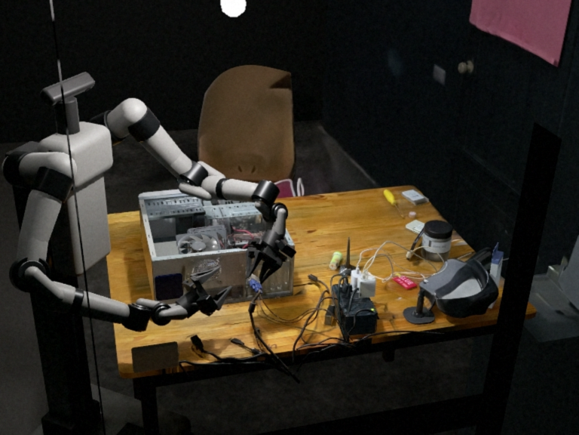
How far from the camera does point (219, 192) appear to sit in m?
2.123

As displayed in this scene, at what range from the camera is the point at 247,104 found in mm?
3493

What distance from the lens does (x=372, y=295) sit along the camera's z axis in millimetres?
2108

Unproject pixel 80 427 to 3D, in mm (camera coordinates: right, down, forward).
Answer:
(-699, 701, 2462)

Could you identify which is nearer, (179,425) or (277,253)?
(277,253)

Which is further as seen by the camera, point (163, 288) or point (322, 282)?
point (322, 282)

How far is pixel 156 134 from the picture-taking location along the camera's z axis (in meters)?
2.099

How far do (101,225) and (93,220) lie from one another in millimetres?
47

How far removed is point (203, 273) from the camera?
1966mm

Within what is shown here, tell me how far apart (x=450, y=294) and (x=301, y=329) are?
0.497 metres

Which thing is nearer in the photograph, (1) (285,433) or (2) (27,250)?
(2) (27,250)

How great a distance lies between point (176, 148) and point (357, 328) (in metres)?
0.734

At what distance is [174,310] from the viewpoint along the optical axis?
188.7 centimetres

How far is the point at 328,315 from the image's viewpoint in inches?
82.24

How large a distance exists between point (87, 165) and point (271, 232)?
1.727ft

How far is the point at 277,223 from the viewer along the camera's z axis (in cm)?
202.6

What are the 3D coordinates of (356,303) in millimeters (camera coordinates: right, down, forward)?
(188, 243, 2079)

